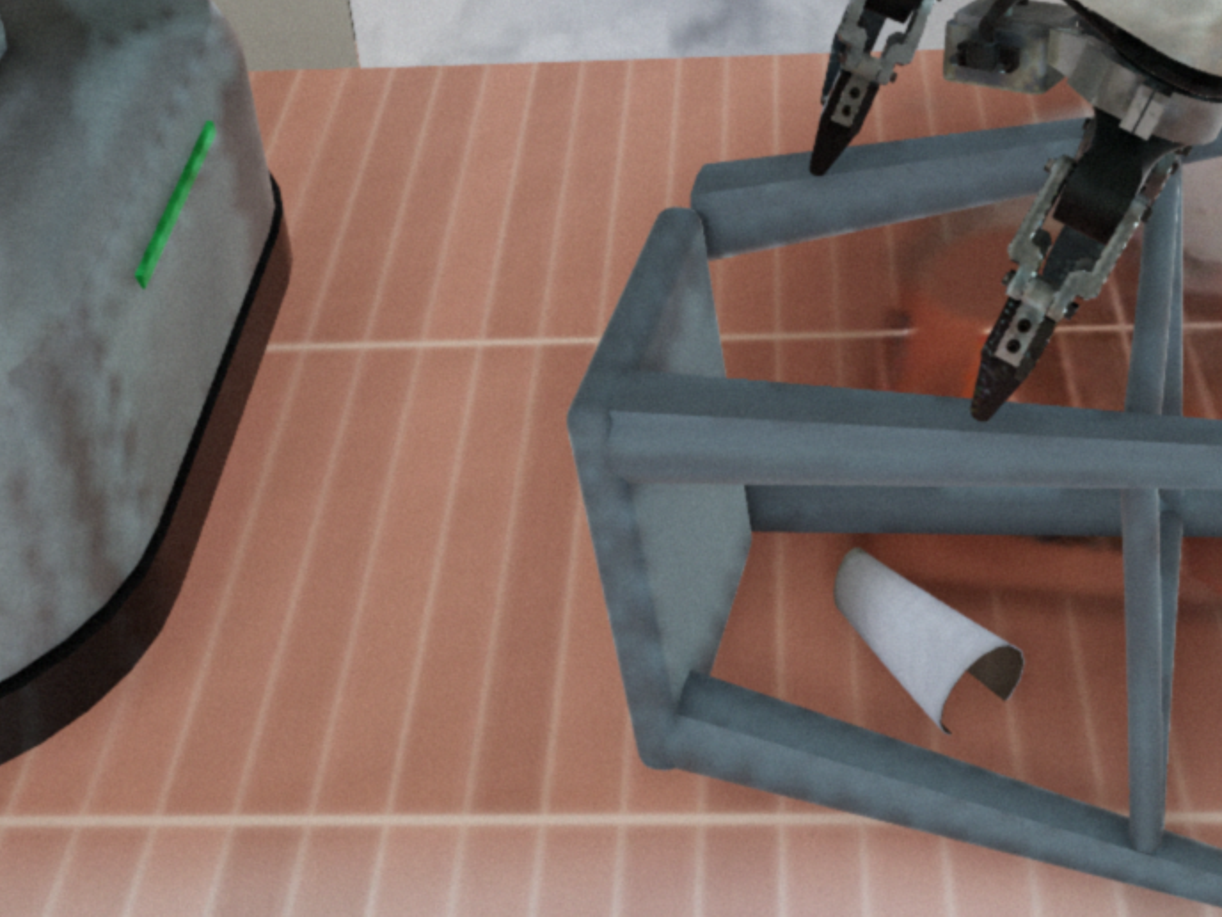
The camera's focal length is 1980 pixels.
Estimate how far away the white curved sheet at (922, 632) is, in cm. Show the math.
Real size ≈ 4.7 cm
Opposite edges: (895, 677), (942, 602)
Size in the image = sqrt((942 - 895)^2 + (677 - 602)^2) = 89 px
Distance = focal length * real size / size in the image = 1980 * 4.7 / 89 = 104.6 cm
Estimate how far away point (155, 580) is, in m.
1.039
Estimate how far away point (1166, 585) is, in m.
1.062
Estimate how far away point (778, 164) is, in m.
1.039
